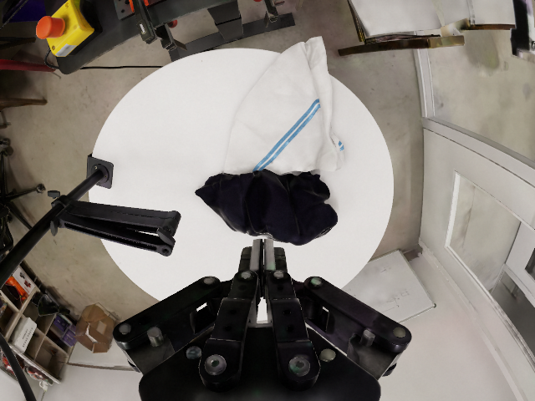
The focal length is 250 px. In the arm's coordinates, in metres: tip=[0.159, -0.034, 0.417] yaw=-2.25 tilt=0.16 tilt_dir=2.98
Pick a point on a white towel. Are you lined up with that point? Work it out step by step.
White towel: pixel (269, 118)
Spot straight below the gripper: (251, 126)
Offset right in the picture ~ 0.040 m
Offset up in the picture ~ 0.019 m
Picture right, in the arm's axes = (cos(yaw), sin(yaw)) = (cos(-2.25), sin(-2.25)) = (-0.628, -0.778)
Picture up, in the arm's axes = (-sin(yaw), cos(yaw)) = (0.778, -0.628)
Move = offset right * picture right + offset up * picture up = 0.040 * (-0.628, -0.778) + 0.019 * (0.778, -0.628) = (-0.010, -0.043) m
Goal = tip + move = (0.159, -0.034) + (-0.010, -0.043) = (0.149, -0.077) m
Distance to move = sqrt((-0.010)**2 + (-0.043)**2) = 0.044 m
Lined up (within 0.02 m)? 0.044 >= 0.02, so no
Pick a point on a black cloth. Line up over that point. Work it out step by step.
Black cloth: pixel (283, 217)
Spot straight below the gripper: (251, 126)
Offset right in the picture ~ 0.064 m
Offset up in the picture ~ -0.178 m
Picture right, in the arm's axes = (cos(yaw), sin(yaw)) = (cos(-2.25), sin(-2.25)) = (-0.628, -0.778)
Picture up, in the arm's axes = (-sin(yaw), cos(yaw)) = (0.778, -0.628)
Move = offset right * picture right + offset up * picture up = 0.064 * (-0.628, -0.778) + (-0.178) * (0.778, -0.628) = (-0.179, 0.062) m
Goal = tip + move = (0.159, -0.034) + (-0.179, 0.062) = (-0.020, 0.028) m
Distance to move = sqrt((-0.179)**2 + 0.062**2) = 0.189 m
Lined up already (within 0.02 m)? 0.189 >= 0.02, so no
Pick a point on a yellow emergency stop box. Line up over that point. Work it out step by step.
Yellow emergency stop box: pixel (77, 12)
Spot straight below the gripper: (251, 126)
Offset right in the picture ~ -0.279 m
Offset up in the picture ~ 0.258 m
Picture right, in the arm's axes = (cos(yaw), sin(yaw)) = (cos(-2.25), sin(-2.25)) = (-0.628, -0.778)
Picture up, in the arm's axes = (-sin(yaw), cos(yaw)) = (0.778, -0.628)
Move = offset right * picture right + offset up * picture up = -0.279 * (-0.628, -0.778) + 0.258 * (0.778, -0.628) = (0.376, 0.055) m
Goal = tip + move = (0.159, -0.034) + (0.376, 0.055) = (0.535, 0.021) m
Distance to move = sqrt(0.376**2 + 0.055**2) = 0.380 m
Lined up already (within 0.02 m)? 0.380 >= 0.02, so no
